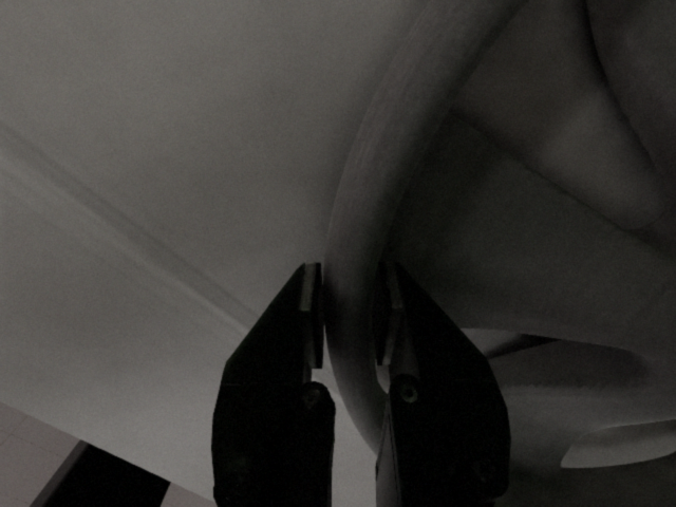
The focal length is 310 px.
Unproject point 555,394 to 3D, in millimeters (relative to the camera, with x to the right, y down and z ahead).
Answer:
(93, 60, 131)

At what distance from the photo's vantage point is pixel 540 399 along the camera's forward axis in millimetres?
138

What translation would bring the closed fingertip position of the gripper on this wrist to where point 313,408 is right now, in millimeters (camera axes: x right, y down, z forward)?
(-8, 14, -51)

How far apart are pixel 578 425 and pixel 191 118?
215mm

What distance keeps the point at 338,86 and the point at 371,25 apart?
0.02 m

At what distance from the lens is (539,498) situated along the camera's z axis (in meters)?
0.16

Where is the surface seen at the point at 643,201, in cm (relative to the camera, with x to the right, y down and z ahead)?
(12.3, -2.1, 12.3)

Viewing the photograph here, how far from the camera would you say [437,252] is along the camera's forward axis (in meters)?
0.12

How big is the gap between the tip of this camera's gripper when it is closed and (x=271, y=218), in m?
0.05

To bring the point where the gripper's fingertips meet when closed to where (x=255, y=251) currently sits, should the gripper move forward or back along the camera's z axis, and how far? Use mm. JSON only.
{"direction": "forward", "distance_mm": 27}

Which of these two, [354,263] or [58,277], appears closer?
[354,263]

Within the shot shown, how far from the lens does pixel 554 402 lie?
13.5 cm

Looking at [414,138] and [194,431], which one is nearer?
[414,138]

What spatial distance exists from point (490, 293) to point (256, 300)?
0.10 m

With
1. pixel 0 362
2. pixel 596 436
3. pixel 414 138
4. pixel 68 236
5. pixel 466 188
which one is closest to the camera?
pixel 414 138

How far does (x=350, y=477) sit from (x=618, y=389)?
171 mm

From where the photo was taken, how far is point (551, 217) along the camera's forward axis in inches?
3.93

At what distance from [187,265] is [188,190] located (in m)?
0.04

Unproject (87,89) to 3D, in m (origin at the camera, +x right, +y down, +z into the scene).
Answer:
(-0.087, -0.057, 0.106)

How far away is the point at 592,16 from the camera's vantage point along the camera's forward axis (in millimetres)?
92

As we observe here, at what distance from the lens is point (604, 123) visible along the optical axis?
11.0 centimetres

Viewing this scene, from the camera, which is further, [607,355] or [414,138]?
[607,355]

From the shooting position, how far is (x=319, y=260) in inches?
5.32

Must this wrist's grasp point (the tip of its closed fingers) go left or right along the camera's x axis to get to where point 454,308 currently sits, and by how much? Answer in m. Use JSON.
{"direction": "right", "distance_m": 0.044}

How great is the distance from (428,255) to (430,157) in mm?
36

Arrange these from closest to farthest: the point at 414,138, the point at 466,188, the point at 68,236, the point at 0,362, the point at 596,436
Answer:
the point at 414,138, the point at 466,188, the point at 68,236, the point at 0,362, the point at 596,436

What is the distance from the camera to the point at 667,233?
10.3 centimetres
